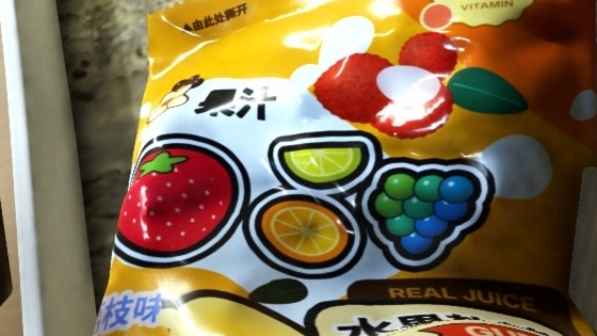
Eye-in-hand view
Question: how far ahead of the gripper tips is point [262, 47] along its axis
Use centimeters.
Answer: 2.1 cm from the fingertips.

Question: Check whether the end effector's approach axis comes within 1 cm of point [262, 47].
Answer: No.

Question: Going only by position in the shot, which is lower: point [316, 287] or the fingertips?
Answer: Point [316, 287] is lower in the shot.

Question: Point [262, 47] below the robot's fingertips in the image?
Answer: No.

